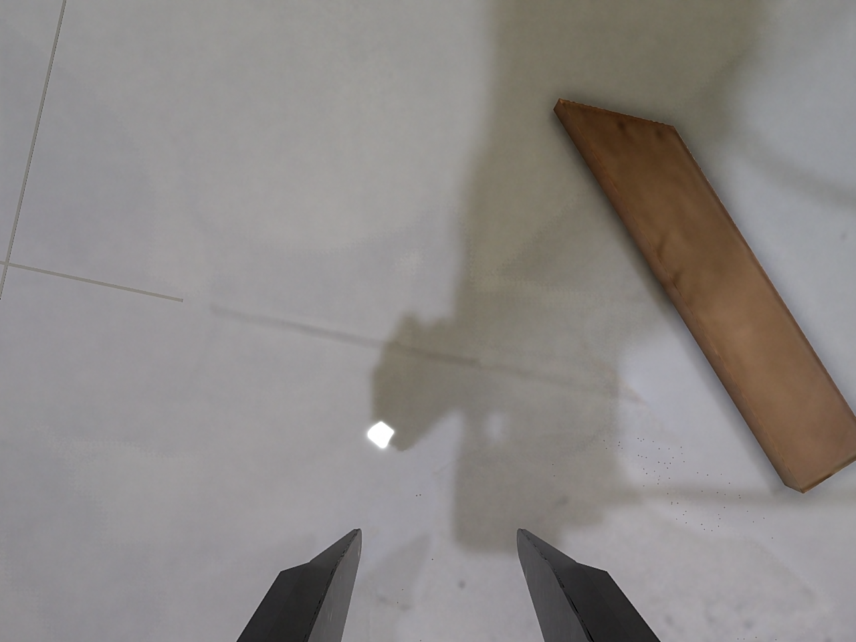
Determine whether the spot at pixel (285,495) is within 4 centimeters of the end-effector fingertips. nope
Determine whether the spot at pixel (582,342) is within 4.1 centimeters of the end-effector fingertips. nope
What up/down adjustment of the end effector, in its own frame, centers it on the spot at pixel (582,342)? up 5.8 centimeters
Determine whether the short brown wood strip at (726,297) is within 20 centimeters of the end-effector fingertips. yep
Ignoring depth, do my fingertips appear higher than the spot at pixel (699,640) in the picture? yep
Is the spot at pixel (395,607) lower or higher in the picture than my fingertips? lower
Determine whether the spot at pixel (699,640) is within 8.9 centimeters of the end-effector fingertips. nope
